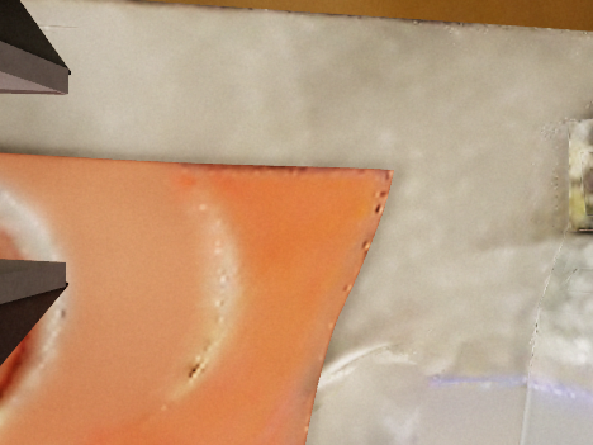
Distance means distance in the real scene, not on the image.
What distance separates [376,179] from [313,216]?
1.03 inches

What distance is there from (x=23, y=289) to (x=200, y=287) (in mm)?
78

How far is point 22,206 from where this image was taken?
204 mm

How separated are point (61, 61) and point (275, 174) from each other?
0.082 m

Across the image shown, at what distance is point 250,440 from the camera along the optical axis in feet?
0.715

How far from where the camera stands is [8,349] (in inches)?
5.38

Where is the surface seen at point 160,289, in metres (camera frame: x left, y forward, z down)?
(0.045, 0.212, 0.022)

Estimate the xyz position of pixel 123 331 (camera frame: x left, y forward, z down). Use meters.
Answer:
(0.056, 0.210, 0.036)

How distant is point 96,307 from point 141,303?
14mm

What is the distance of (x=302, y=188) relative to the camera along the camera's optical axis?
0.218 m

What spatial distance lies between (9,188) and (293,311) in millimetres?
99

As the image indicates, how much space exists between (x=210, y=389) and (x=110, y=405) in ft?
0.106

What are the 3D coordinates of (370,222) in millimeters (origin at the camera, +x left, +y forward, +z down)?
(-26, 222, 0)

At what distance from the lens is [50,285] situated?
0.497 feet

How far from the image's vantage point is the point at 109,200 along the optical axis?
20.8cm

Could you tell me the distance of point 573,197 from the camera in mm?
233

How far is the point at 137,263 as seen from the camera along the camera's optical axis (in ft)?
0.689

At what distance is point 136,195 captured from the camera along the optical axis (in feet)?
0.687
